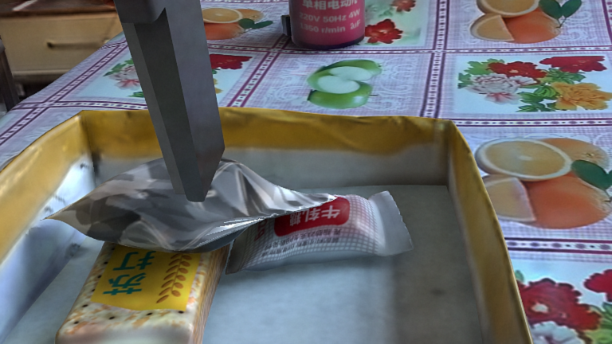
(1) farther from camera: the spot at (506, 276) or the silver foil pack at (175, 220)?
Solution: The silver foil pack at (175, 220)
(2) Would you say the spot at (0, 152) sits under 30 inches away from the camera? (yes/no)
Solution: Yes
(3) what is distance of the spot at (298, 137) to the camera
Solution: 14 inches
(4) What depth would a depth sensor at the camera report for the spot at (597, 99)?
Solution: 17 inches
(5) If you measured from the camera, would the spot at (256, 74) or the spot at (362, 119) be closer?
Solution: The spot at (362, 119)
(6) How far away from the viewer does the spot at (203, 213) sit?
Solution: 11 inches
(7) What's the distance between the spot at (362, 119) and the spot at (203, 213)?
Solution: 4 inches
